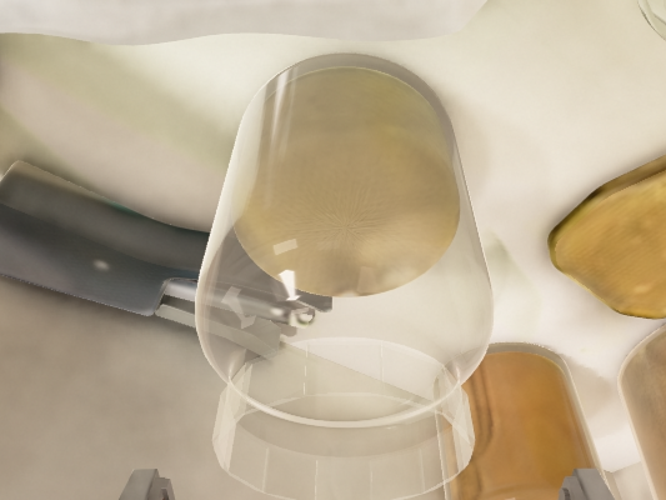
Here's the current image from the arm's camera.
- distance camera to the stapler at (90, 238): 211 millimeters.
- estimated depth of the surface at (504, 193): 220 millimeters.
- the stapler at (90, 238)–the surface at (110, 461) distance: 87 millimeters.
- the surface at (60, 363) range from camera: 221 millimeters.
